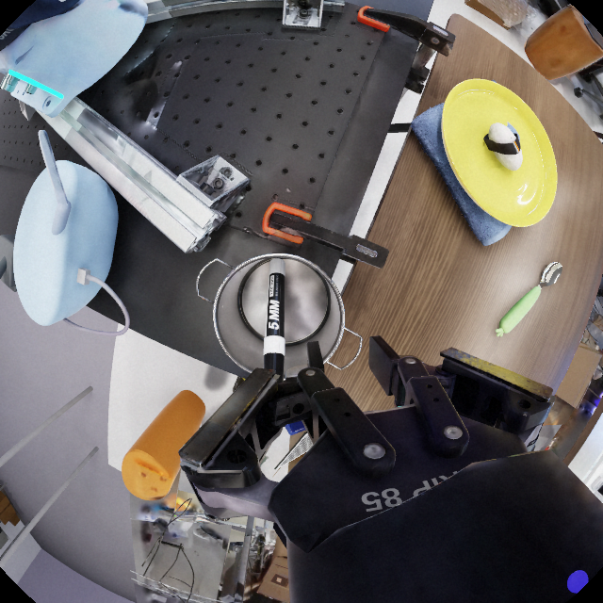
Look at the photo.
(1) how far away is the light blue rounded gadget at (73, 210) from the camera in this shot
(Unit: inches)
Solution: roughly 6.1 inches
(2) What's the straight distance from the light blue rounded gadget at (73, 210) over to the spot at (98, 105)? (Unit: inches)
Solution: roughly 6.9 inches
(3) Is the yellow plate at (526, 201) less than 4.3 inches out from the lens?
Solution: no
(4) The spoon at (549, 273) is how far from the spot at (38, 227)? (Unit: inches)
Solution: roughly 22.8 inches
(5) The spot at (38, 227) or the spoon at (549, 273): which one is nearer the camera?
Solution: the spot at (38, 227)
